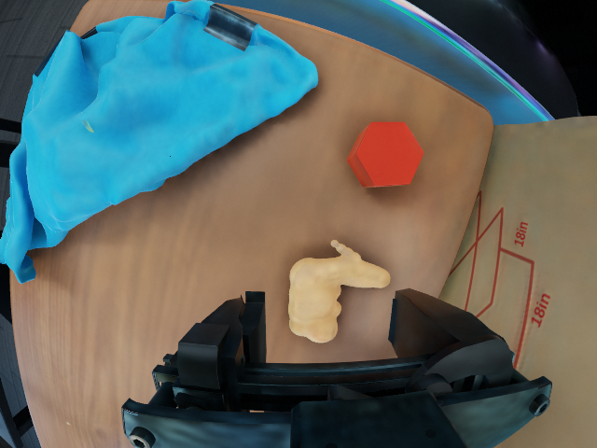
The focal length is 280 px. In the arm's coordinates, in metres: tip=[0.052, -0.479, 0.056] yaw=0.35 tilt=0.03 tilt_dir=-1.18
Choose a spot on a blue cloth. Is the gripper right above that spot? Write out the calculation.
Blue cloth: pixel (152, 91)
Spot straight below the gripper: (323, 292)
Gap right in the image ≈ -0.094 m
Gap up in the image ≈ 0.109 m
Image right, in the arm's axes = (cos(yaw), sin(yaw)) = (cos(0.35), sin(0.35)) = (0.939, 0.343)
Image up, in the arm's axes = (-sin(yaw), cos(yaw)) = (-0.343, 0.939)
Move = gap right · image right + gap up · image up = -0.094 · (0.939, 0.343) + 0.109 · (-0.343, 0.939) = (-0.126, 0.070) m
New position = tip + move = (0.052, -0.479) + (-0.126, 0.070) = (-0.074, -0.409) m
Length of the move = √((-0.126)² + 0.070²) = 0.144 m
Lined up (within 0.02 m)? 0.144 ≥ 0.02, so no
